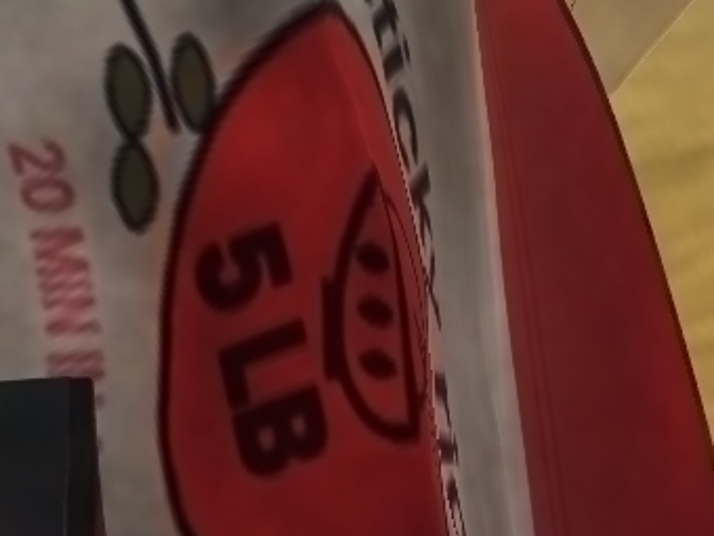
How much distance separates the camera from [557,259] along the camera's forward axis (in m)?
0.14

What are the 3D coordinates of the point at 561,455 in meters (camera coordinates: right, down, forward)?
(0.013, 0.012, 0.147)

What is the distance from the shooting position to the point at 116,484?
0.916 ft

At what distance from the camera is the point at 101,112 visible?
0.883ft

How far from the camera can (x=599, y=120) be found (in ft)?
0.42

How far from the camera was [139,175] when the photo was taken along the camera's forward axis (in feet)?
0.89

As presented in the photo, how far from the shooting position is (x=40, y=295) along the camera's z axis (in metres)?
0.28

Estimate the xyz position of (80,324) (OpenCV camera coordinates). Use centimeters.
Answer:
(-3.4, 0.7, 28.0)

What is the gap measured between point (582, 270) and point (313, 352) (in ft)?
0.41

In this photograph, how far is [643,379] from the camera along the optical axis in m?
0.13

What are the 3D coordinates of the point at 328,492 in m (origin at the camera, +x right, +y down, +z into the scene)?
(-0.003, 0.026, 0.262)

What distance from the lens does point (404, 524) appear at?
0.26m

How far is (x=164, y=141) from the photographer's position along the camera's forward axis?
0.877 feet
